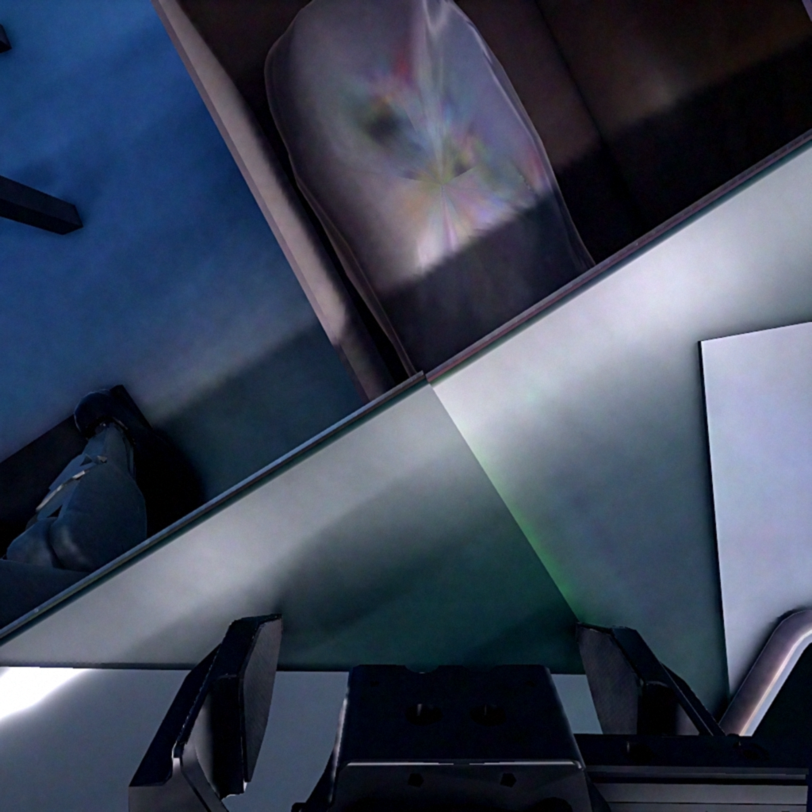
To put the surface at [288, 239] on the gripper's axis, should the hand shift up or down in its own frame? up
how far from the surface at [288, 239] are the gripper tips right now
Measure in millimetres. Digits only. 371
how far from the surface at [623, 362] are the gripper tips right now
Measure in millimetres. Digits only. 92
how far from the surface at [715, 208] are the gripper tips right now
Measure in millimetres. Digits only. 141
